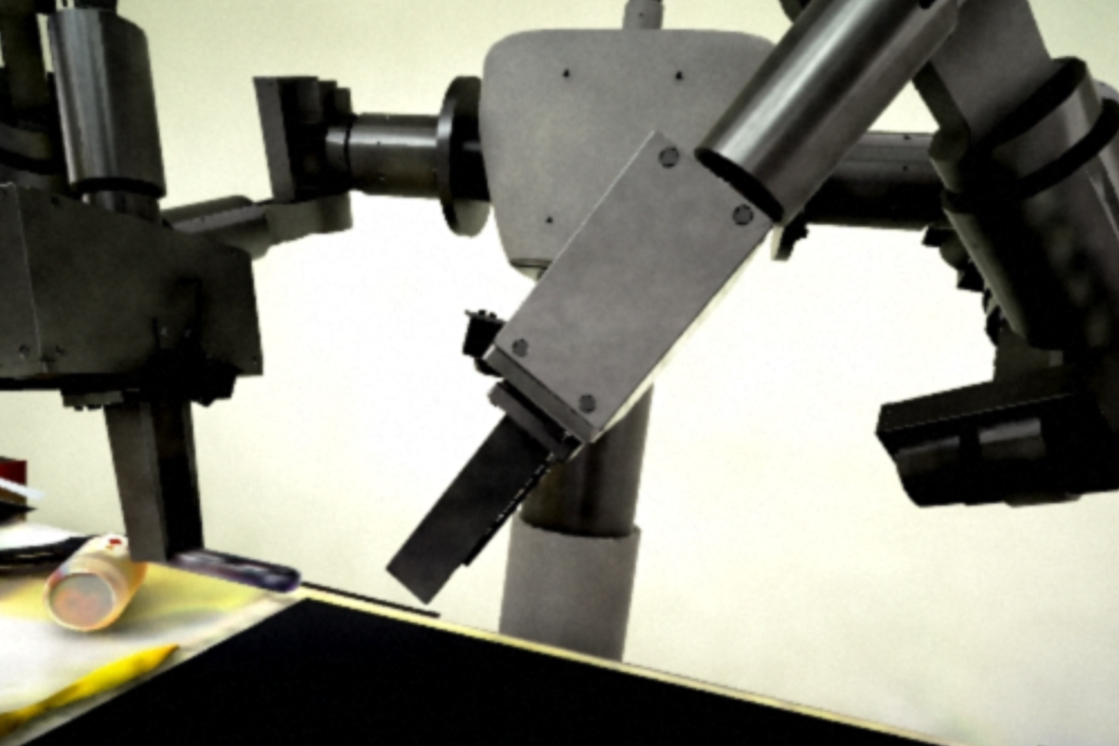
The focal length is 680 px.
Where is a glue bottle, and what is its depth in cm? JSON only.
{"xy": [97, 585], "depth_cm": 56.9}
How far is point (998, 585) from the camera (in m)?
1.604
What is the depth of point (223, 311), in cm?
42.1
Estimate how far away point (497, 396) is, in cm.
24.1
